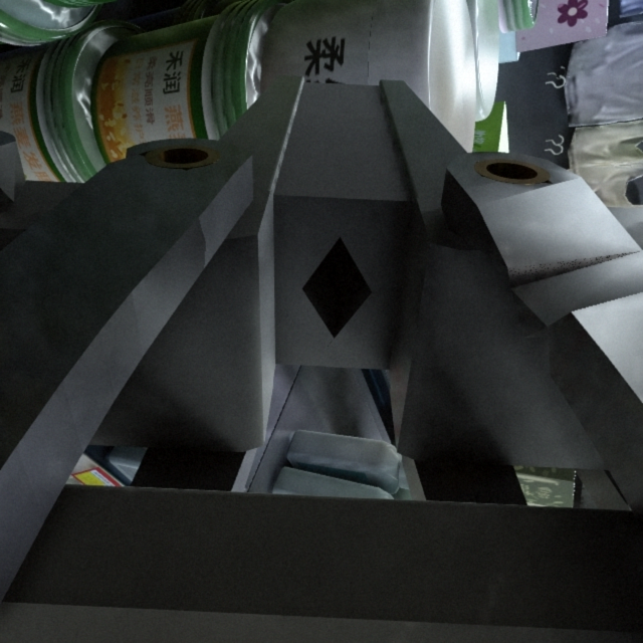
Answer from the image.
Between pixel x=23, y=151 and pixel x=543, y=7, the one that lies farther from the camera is pixel x=543, y=7.
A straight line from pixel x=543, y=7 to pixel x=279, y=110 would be 75.7 cm long.
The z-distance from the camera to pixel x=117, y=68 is 26.4 cm.
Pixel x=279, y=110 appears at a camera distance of 7.9 cm.
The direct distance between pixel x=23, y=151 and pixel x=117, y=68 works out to 6.9 cm.
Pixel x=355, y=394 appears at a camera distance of 87.2 cm.
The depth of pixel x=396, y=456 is 63.4 cm.
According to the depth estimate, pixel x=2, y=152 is 4.6 cm from the camera.
